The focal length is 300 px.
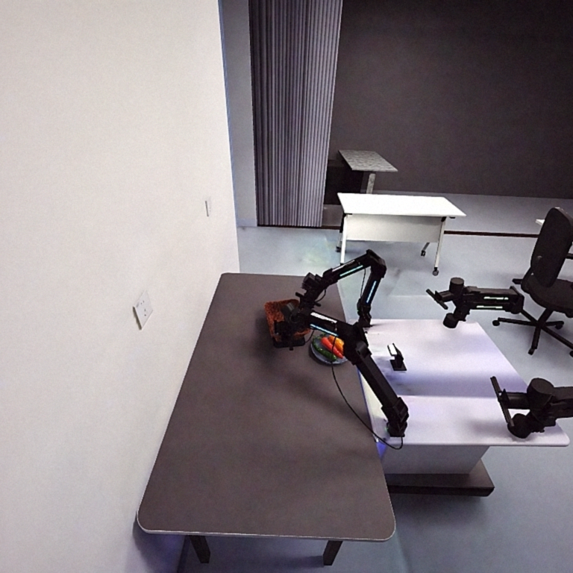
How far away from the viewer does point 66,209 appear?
59.3 centimetres

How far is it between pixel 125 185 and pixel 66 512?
0.760 meters

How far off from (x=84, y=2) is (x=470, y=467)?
88.19 inches

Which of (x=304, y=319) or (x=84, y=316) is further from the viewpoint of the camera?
(x=304, y=319)

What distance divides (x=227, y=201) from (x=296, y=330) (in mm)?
1233

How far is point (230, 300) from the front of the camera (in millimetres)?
1769

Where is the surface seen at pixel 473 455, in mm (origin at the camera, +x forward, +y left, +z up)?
(1467, -916, -829)

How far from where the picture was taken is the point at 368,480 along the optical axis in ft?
3.305

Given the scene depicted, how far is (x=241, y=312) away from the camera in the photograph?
168.5 cm

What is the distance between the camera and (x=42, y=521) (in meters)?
0.554

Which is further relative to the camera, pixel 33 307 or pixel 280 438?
pixel 280 438

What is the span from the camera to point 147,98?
909mm

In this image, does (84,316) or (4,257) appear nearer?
(4,257)

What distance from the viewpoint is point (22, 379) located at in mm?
503

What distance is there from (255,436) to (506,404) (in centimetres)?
89.1

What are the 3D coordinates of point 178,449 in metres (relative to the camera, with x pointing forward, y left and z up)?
(1.062, 0.383, -0.579)

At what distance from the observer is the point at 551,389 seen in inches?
37.71

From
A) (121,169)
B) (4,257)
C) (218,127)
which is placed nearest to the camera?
(4,257)

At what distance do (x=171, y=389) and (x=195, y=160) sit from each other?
3.305 feet

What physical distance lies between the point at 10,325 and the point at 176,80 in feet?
3.493

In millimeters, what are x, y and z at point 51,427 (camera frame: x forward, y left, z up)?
(569, 448, -269)

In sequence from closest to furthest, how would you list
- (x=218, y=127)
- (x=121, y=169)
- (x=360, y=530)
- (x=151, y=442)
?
(x=121, y=169) < (x=360, y=530) < (x=151, y=442) < (x=218, y=127)

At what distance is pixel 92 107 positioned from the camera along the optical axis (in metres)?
0.660
